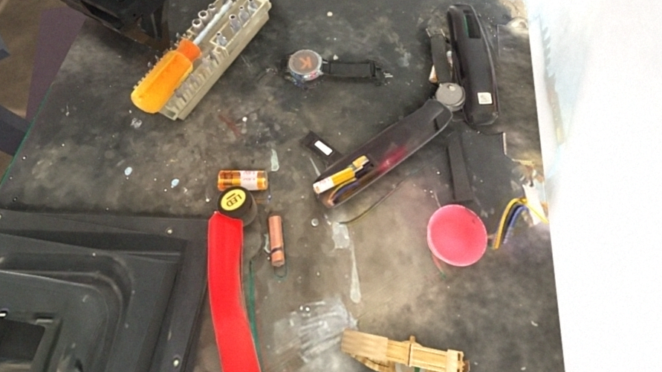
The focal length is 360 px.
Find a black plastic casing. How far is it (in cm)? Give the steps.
Pixel: (475, 111)
Edges: (454, 67), (491, 60)
Size in pixels = √((491 − 454)² + (67 − 60)²) = 38 px
Physical size ≈ 4.5 cm
Distance from the camera = focal length × physical size / size in pixels = 360 × 4.5 / 38 = 42.6 cm
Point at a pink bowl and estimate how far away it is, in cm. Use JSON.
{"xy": [457, 222], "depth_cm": 37.7}
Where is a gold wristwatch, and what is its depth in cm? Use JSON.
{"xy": [423, 361], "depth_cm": 30.0}
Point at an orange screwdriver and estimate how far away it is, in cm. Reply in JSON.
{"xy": [171, 71], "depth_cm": 38.1}
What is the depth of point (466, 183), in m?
0.394
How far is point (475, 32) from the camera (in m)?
0.456
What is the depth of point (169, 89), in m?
0.381
